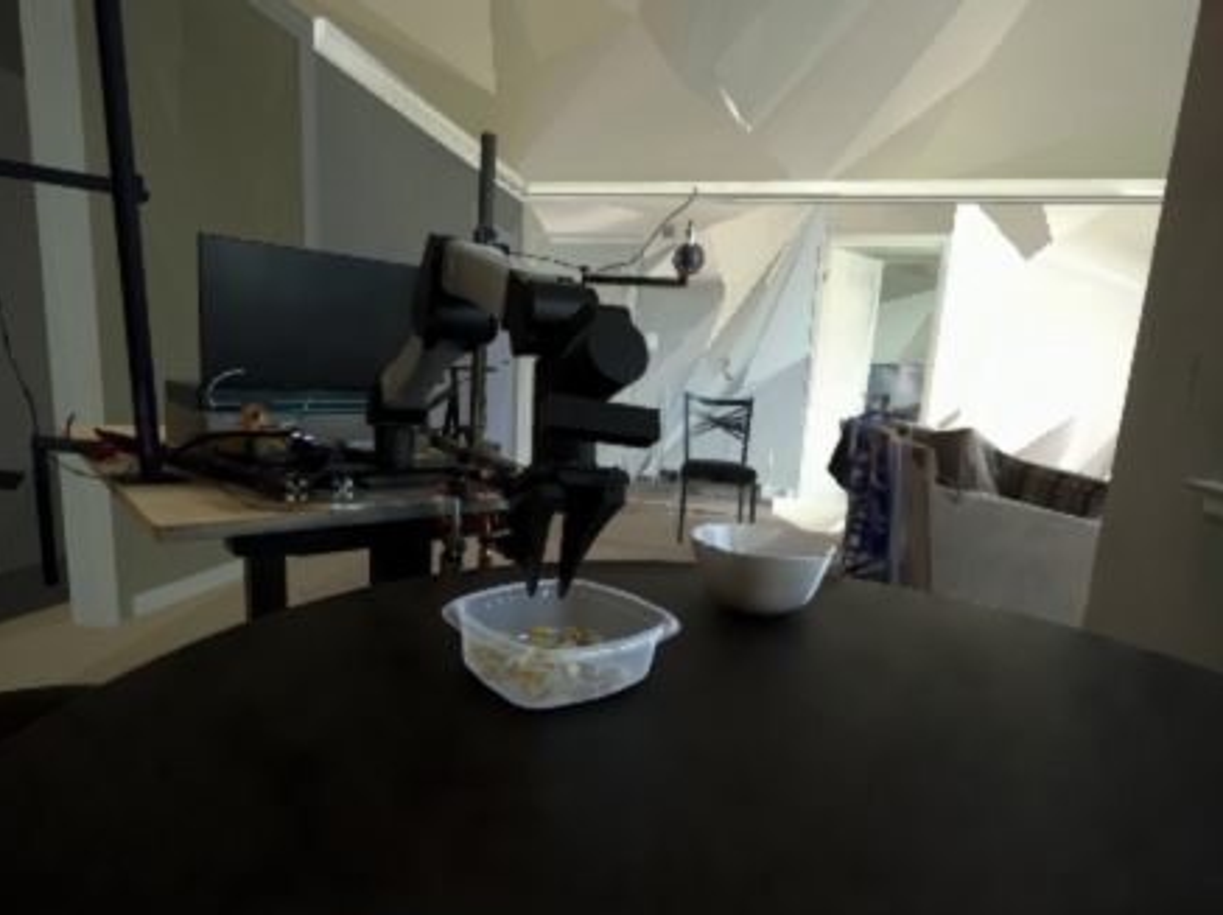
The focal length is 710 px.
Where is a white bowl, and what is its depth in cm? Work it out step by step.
Position in the image: (776, 586)
Endpoints: (697, 568), (827, 568)
Size in pixels = 827 - 697 = 130 px
Real size ≈ 13.9 cm
Depth = focal length * real size / size in pixels = 710 * 13.9 / 130 = 75.9 cm
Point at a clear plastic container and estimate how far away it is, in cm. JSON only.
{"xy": [513, 611], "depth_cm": 66.3}
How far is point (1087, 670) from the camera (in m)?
0.69
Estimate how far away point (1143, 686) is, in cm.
65.8
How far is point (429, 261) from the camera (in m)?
0.79
